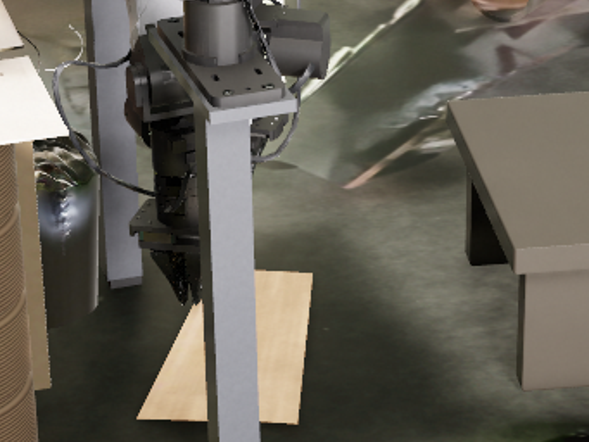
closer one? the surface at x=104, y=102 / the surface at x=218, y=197 Of the surface at x=104, y=102 and the surface at x=218, y=197, the shallower in depth is the surface at x=218, y=197.
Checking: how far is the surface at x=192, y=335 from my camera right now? The camera is separated from the surface at x=192, y=335 by 8.5 ft.
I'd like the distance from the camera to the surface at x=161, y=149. The image puts the surface at x=161, y=149 at a depth of 7.5 ft.
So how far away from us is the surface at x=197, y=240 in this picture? The surface at x=197, y=240 sits 7.6 ft from the camera.
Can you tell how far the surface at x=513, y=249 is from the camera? Along the camera's viewing axis, the surface at x=513, y=249 is 7.8 ft out.
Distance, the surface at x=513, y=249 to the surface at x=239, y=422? The surface at x=239, y=422 lies at a distance from the surface at x=513, y=249 of about 1.1 ft.
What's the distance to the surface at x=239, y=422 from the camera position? The surface at x=239, y=422 sits 7.5 ft from the camera.
